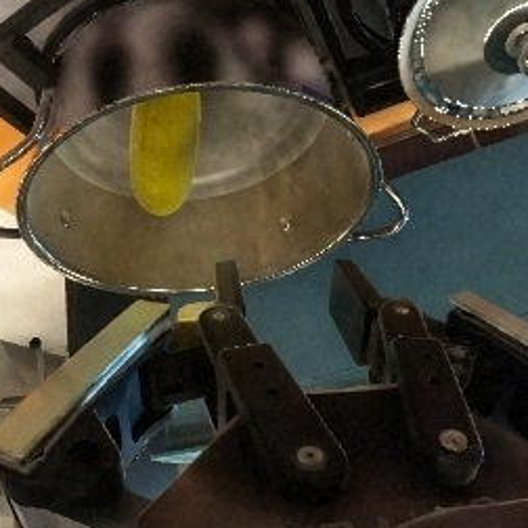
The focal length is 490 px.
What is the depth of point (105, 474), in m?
0.073
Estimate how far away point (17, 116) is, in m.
0.200
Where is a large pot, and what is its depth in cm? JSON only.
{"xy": [254, 200], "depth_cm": 23.7}
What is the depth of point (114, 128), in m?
0.203
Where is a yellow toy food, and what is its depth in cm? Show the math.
Location: (151, 179)
Edge pixels: (130, 154), (196, 154)
Size in pixels = 196 - 130 = 66 px
Physical size ≈ 2.7 cm
Depth = focal length × physical size / size in pixels = 490 × 2.7 / 66 = 20.0 cm
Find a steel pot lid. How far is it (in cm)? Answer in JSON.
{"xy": [480, 24], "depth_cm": 13.0}
